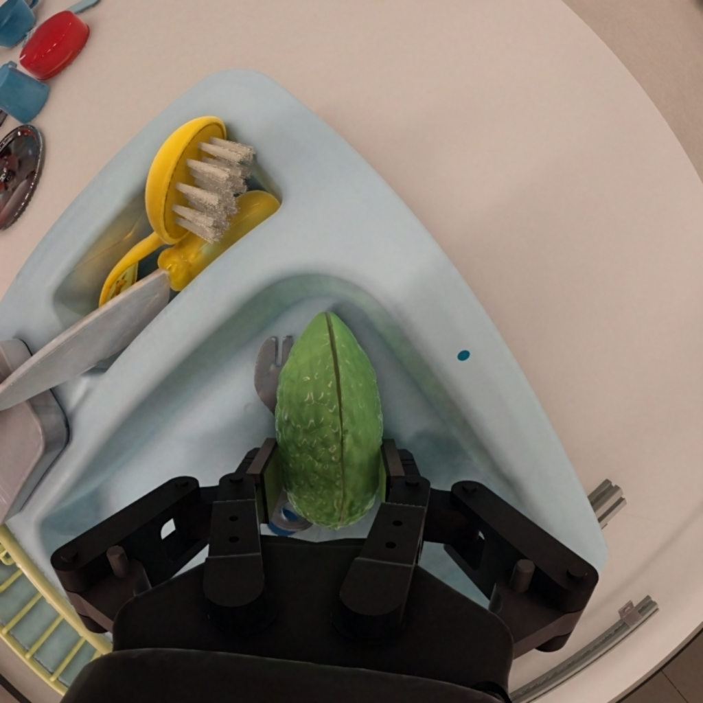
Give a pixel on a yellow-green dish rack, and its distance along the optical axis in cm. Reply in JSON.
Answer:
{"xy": [7, 536], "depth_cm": 10.9}

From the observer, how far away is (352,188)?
0.102 m

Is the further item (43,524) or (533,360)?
(533,360)

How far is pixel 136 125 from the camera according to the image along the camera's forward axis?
18.9cm

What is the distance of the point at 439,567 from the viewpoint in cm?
17.5

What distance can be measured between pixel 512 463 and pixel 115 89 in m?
0.341

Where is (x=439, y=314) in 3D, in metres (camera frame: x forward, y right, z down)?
(0.106, 0.026, -0.011)

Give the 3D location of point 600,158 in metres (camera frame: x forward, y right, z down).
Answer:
(0.195, 0.180, -0.140)

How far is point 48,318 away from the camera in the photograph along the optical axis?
10.4 centimetres

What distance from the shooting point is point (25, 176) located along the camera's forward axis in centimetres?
18.7

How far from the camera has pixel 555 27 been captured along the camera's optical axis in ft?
0.597

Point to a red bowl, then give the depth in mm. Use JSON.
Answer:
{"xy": [60, 62], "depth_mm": 168}

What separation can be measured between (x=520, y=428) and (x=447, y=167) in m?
0.162

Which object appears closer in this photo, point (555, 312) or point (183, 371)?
point (183, 371)

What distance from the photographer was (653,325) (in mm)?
207

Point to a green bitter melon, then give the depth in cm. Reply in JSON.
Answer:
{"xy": [314, 407], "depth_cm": 13.0}

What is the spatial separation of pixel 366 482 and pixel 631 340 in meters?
0.216

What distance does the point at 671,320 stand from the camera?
206 mm

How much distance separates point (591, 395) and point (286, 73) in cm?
29.7

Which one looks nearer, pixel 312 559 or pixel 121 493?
pixel 312 559

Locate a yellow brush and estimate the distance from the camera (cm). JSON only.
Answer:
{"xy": [172, 180], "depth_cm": 8.3}
